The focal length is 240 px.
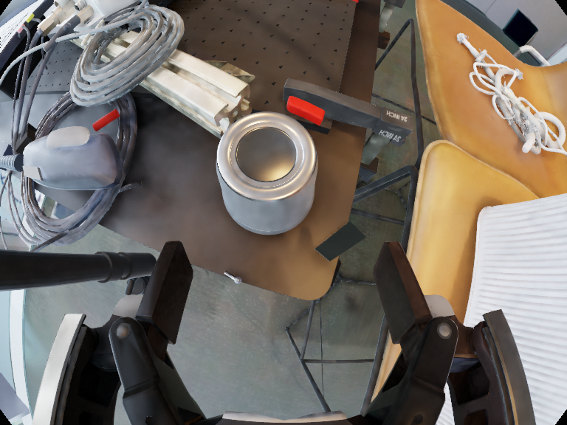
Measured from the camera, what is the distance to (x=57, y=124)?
20.1 centimetres

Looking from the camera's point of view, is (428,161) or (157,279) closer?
(157,279)

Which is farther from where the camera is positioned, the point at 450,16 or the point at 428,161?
the point at 450,16

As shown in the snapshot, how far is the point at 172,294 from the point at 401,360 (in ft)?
0.29

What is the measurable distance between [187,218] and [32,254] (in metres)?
0.13

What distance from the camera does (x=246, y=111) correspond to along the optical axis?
19.1cm

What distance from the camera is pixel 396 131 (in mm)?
174

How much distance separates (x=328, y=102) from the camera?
0.584ft

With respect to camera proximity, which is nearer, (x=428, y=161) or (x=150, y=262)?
(x=150, y=262)

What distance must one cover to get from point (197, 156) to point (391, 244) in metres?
0.18

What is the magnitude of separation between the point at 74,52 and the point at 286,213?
0.43m

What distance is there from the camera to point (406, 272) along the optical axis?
0.248 feet

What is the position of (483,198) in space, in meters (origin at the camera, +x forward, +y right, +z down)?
(0.207, 0.231, -0.016)

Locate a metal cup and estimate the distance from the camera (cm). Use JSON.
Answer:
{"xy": [255, 162], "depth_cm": 13.0}

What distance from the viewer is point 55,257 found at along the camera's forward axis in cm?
7.5

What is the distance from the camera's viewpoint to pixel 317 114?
18.9 centimetres

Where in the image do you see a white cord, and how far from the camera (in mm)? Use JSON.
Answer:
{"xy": [525, 126], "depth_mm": 243}

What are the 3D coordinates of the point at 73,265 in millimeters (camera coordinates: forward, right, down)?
(86, -107, 27)

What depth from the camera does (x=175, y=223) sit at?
0.624ft
